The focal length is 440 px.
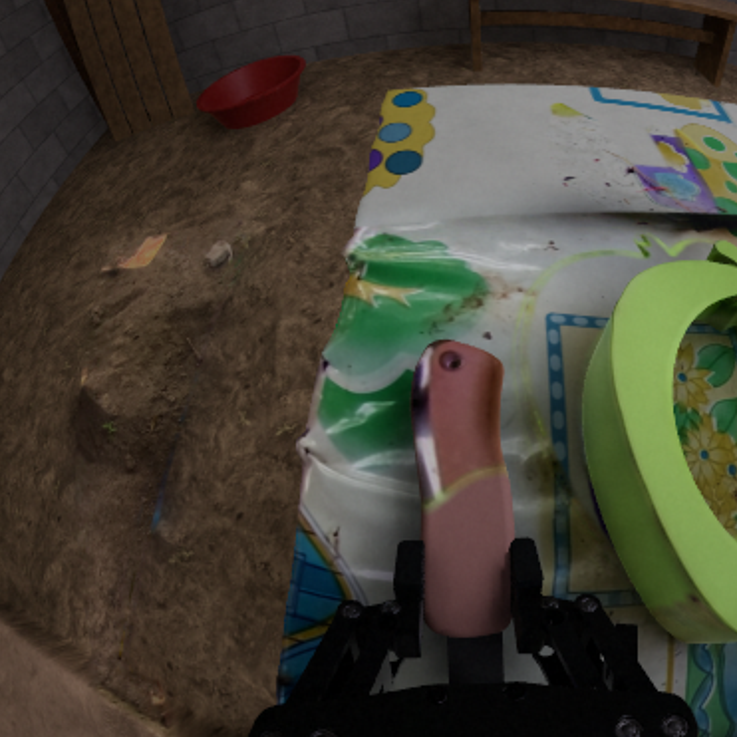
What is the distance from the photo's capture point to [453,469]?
134 mm

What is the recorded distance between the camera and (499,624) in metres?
0.109

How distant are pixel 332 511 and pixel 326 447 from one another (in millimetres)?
26

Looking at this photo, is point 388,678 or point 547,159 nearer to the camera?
point 388,678

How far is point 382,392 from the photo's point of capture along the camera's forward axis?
0.599 feet

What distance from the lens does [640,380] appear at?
0.402ft

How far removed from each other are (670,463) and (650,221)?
6.76 inches

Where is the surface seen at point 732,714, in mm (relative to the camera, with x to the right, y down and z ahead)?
(125, 137, 86)

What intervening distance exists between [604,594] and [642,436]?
6.3 centimetres

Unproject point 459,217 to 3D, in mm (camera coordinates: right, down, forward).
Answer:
(49, -84, 229)

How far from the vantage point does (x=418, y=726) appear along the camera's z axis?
0.220 ft

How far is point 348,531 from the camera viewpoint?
156 mm

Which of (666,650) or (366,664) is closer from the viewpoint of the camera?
(366,664)

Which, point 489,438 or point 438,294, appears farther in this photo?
point 438,294

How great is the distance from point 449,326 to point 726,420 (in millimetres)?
135

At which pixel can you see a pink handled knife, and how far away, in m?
(453,477), 0.133 m

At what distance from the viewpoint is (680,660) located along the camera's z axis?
0.106 metres

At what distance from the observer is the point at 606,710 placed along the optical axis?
0.200ft
